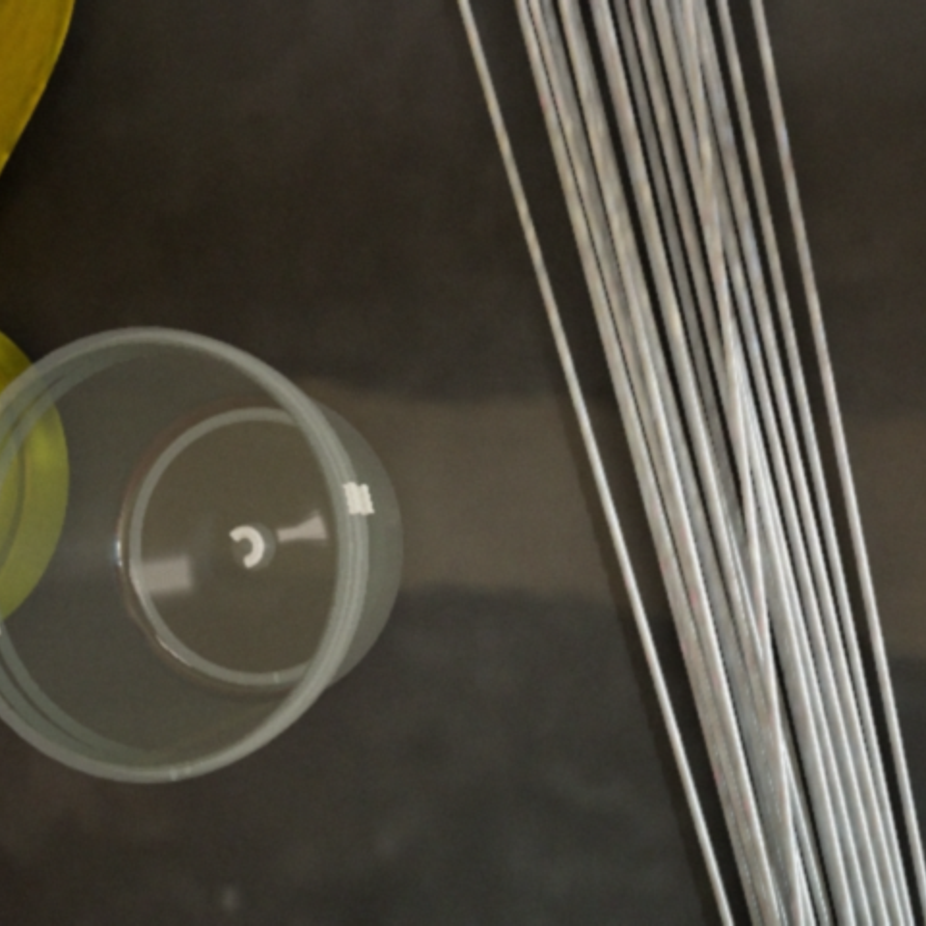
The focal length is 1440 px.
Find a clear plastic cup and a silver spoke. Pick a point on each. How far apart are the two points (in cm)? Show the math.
Clear plastic cup: at (209, 492), depth ≈ 29.5 cm
Silver spoke: at (633, 64), depth ≈ 27.8 cm
Difference in the image plane ≈ 11.9 cm
Depth difference = 29.5 - 27.8 = 1.7 cm
Total distance = √(difference in the image plane² + depth difference²) = √(11.9² + 1.7²) = 12.0 cm
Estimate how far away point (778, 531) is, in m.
0.267
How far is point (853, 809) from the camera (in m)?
0.263
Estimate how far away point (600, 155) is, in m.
0.275
